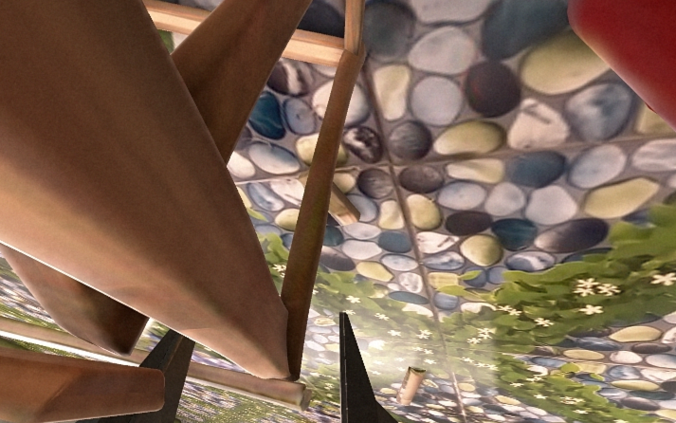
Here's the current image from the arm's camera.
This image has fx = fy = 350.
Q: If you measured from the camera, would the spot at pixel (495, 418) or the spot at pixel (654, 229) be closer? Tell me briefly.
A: The spot at pixel (654, 229) is closer to the camera.
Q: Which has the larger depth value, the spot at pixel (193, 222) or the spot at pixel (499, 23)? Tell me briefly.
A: The spot at pixel (499, 23), by depth.
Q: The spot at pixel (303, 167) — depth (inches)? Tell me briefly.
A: The camera is 13.9 inches from the spot at pixel (303, 167).
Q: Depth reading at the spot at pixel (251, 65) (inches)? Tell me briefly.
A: Around 3.3 inches.
